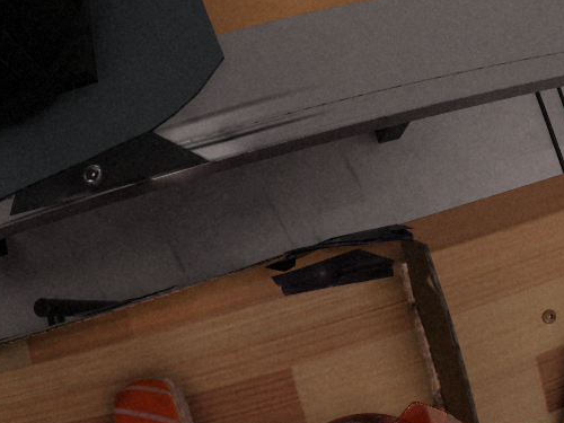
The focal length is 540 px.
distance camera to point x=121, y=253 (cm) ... 77.0
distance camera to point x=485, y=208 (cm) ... 23.5
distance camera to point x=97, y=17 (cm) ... 24.4
